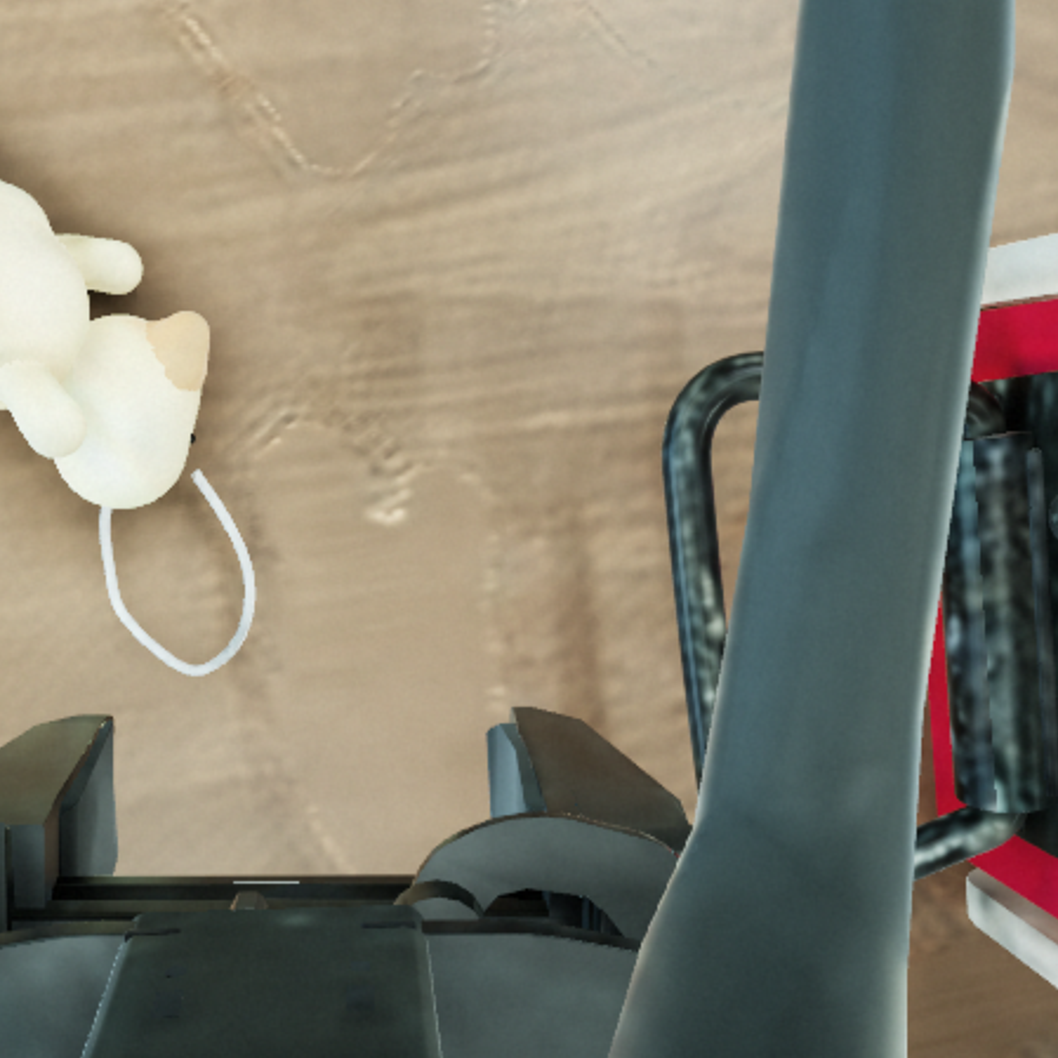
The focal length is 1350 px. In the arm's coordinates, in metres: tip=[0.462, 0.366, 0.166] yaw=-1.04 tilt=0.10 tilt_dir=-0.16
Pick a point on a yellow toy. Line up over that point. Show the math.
Yellow toy: at (20, 300)
Going straight down, the gripper lands at: (304, 672)
Error right in the image ≈ -0.049 m
Error up in the image ≈ 0.071 m
Image right, in the arm's axes = (cos(yaw), sin(yaw)) = (cos(-1.04), sin(-1.04)) = (0.506, -0.862)
Image up, in the arm's axes = (-sin(yaw), cos(yaw)) = (0.862, 0.506)
Move = error right * image right + error up * image up = -0.049 * (0.506, -0.862) + 0.071 * (0.862, 0.506) = (0.036, 0.078) m
Target = tip + move = (0.462, 0.366) + (0.036, 0.078) = (0.498, 0.444) m
Distance to move = sqrt(0.036^2 + 0.078^2) = 0.086 m
Lined up to begin with (within 0.02 m)? 0.086 >= 0.02, so no
